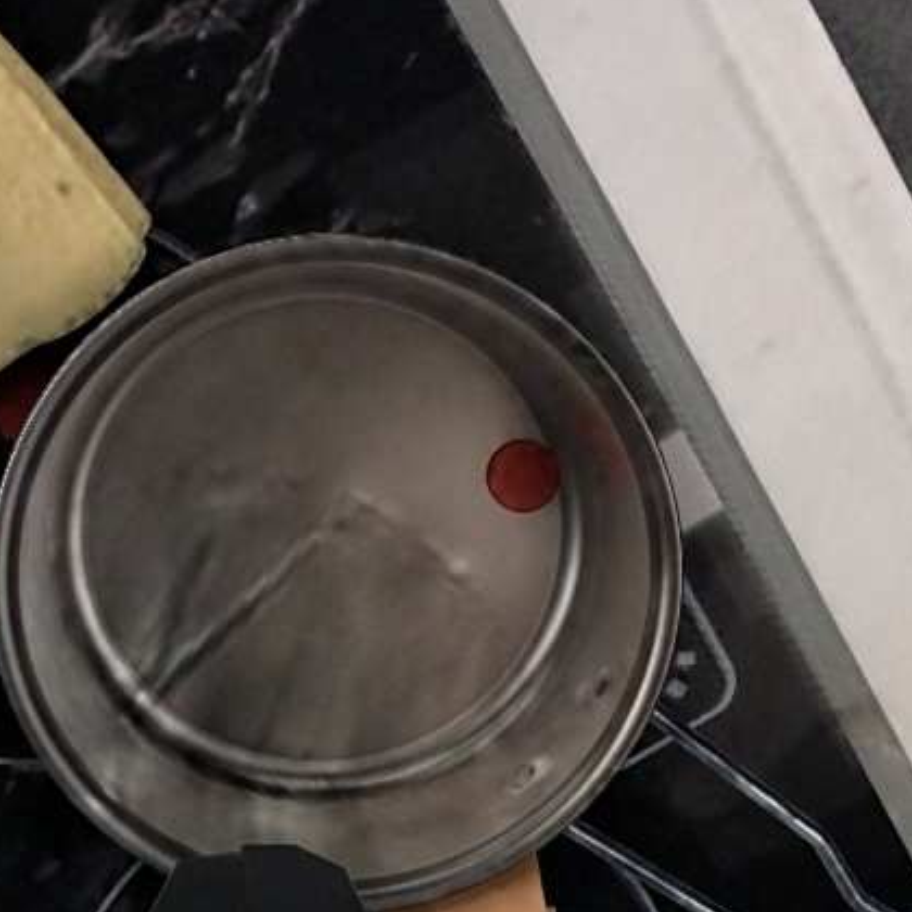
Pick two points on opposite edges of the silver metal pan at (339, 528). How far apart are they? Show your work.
Physical size ≈ 8.5 cm
Edge pixels: (449, 896), (566, 317)
Size in the image = √((566 - 449)² + (896 - 317)²) = 591 px
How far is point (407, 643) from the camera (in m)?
0.217
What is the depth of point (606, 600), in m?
0.207
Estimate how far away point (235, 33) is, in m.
0.208
